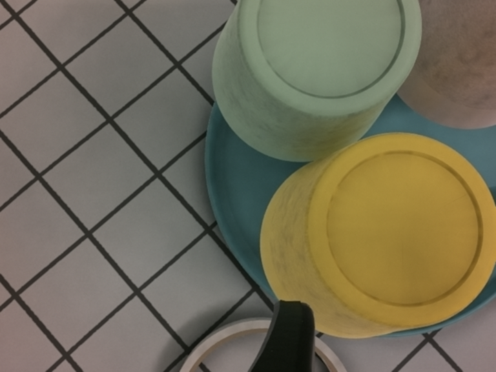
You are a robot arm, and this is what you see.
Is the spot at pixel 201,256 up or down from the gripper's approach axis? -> For pointing at the spot at pixel 201,256, the required vertical shift in the gripper frame is down.
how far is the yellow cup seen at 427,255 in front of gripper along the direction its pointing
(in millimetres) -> The fingertips would come level with the yellow cup seen at 427,255 after a forward move of 48 millimetres.
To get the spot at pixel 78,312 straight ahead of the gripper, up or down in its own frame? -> For pointing at the spot at pixel 78,312, the required vertical shift in the gripper's own frame is down.
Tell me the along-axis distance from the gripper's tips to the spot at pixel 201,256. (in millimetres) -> The approach-axis offset between the TCP and the spot at pixel 201,256 is 170 millimetres.
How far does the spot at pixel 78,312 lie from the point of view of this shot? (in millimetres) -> The z-distance from the camera to the spot at pixel 78,312 is 292 millimetres.
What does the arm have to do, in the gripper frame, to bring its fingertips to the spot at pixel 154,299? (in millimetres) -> In the end effector's own frame, reaching the spot at pixel 154,299 takes a move of 100 millimetres left, 87 millimetres down and 158 millimetres forward.
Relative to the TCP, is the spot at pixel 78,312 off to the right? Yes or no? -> No
